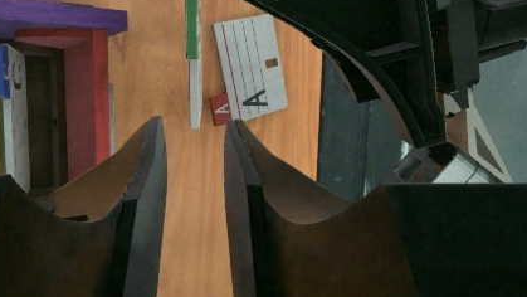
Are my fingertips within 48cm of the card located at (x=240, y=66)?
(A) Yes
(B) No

(A) Yes

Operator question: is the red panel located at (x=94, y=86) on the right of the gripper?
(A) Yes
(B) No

(B) No

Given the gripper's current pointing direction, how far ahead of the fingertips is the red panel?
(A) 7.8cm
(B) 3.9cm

(A) 7.8cm

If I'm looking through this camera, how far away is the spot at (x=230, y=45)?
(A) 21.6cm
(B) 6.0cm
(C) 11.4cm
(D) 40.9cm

(D) 40.9cm

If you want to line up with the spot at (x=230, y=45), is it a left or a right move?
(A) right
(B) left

(A) right

